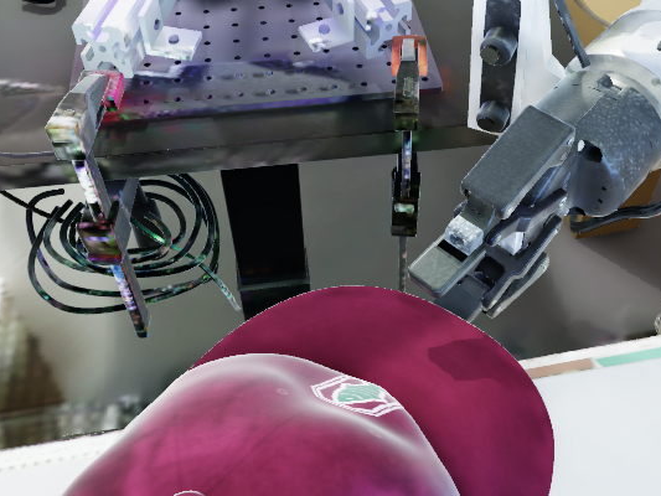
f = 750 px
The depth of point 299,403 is 28 cm.
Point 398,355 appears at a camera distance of 38 cm.
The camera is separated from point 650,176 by 139 cm.
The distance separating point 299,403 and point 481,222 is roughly 15 cm.
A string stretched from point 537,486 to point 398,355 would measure 9 cm.
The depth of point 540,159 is 36 cm.
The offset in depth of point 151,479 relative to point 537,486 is -11 cm.
